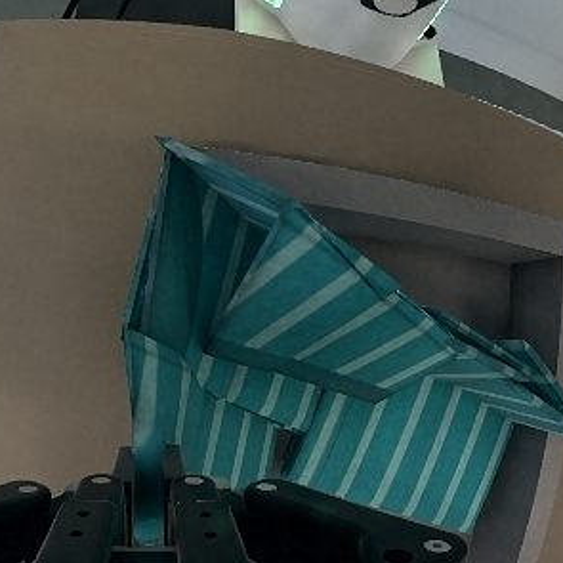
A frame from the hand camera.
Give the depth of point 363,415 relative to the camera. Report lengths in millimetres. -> Around 280 mm.
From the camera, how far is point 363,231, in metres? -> Around 0.306 m.
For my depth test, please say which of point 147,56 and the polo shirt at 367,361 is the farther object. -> Point 147,56.
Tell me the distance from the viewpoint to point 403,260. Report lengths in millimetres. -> Around 325 mm.
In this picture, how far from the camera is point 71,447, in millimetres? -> Around 266 mm.
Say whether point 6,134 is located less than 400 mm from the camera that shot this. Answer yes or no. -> Yes.
